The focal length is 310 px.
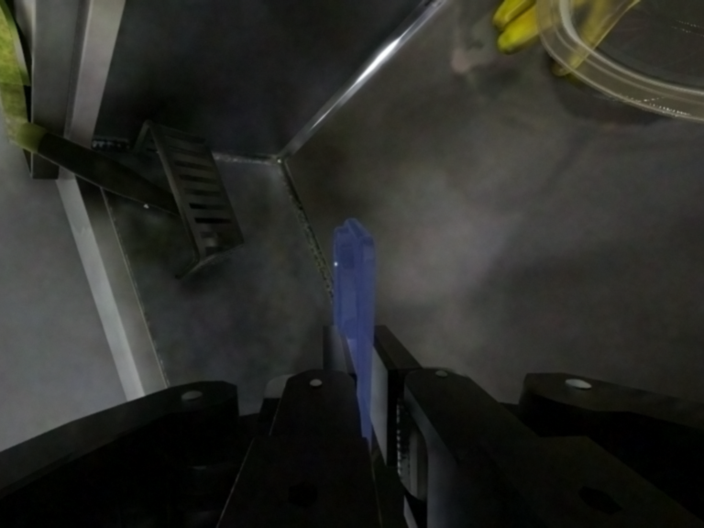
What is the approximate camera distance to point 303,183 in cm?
40.8

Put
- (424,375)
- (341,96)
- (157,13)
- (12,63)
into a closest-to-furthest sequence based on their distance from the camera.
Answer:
(424,375)
(157,13)
(12,63)
(341,96)

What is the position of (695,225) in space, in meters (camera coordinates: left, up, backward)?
(-0.216, 0.024, -0.224)

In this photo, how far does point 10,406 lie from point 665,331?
1.598ft

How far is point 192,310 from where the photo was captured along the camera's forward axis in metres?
0.28

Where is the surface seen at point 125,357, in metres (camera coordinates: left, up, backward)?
(0.199, -0.081, -0.251)

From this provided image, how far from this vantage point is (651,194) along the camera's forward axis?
23.3cm

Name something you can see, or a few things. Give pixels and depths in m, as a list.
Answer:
- dish brush [40,140]: 0.215 m

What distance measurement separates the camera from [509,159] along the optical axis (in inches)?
10.85

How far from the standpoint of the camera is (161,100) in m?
0.26

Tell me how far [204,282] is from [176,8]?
0.704ft

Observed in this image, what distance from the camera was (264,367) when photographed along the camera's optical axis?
30.9 centimetres

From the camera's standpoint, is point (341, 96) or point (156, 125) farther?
point (341, 96)

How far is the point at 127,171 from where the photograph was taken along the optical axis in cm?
25.0

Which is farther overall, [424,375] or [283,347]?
[283,347]

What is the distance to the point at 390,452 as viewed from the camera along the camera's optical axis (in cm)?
6.5

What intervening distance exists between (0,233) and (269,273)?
247mm

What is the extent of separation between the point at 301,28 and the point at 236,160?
6.79 inches
